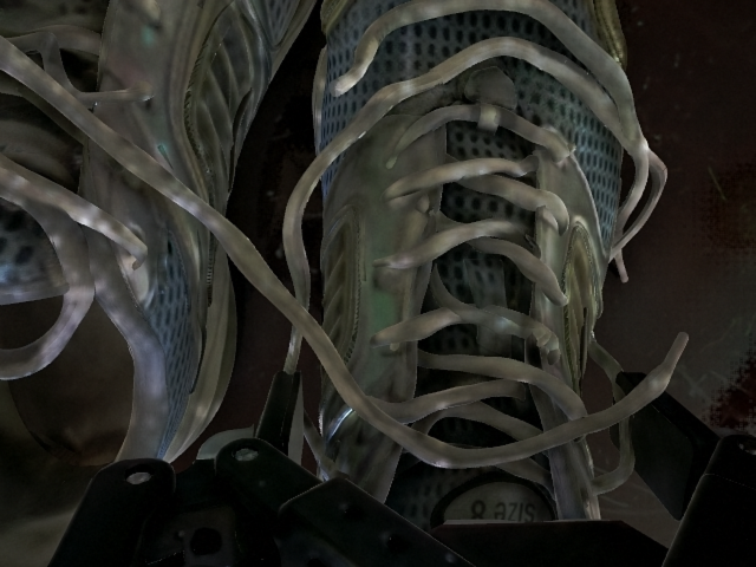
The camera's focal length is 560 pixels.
To be level with the spot at pixel (724, 389), the gripper must still advance 5.7 centimeters.
Compared with the jaws, the spot at pixel (724, 389) is off to the right.
To land the fingertips on the spot at pixel (729, 238), translate the gripper 11.9 centimeters right, 3.6 centimeters up and 5.7 centimeters forward.
Only counting the approach direction, the spot at pixel (740, 345) is forward of the fingertip plane by 5.7 centimeters.
The horizontal offset in the image from the tool tip to the spot at pixel (740, 345) is 13.2 centimeters right.
